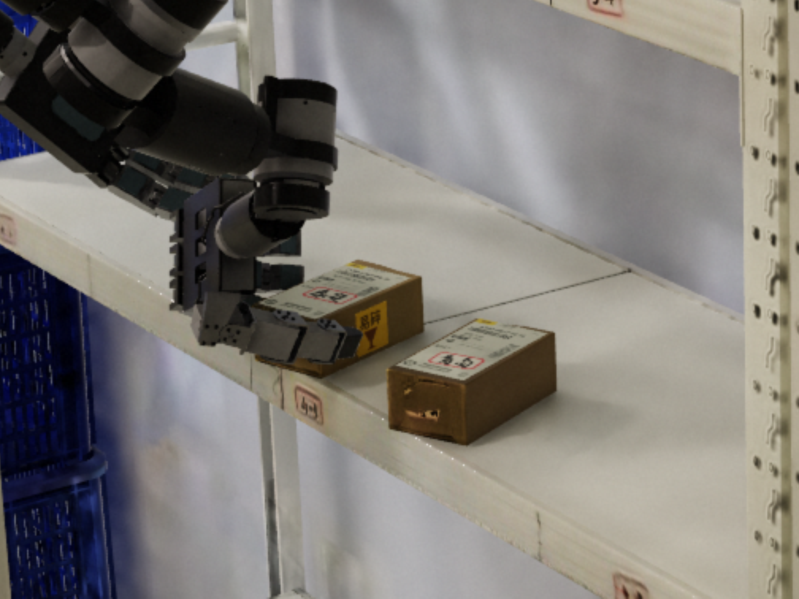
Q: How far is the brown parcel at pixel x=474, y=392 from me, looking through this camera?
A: 10 feet
